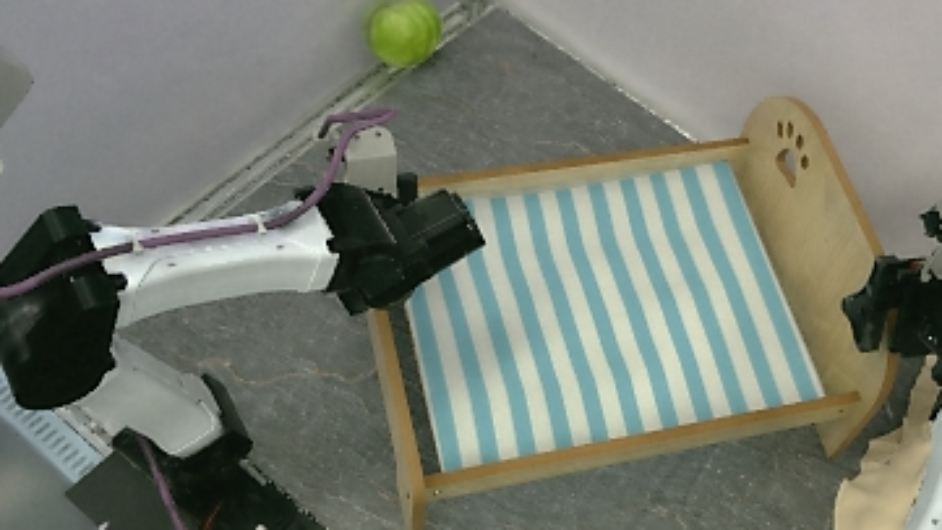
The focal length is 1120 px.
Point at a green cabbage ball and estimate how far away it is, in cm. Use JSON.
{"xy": [397, 37], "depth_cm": 144.4}
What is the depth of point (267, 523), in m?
1.143
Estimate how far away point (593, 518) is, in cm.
121.0
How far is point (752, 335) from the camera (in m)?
1.246
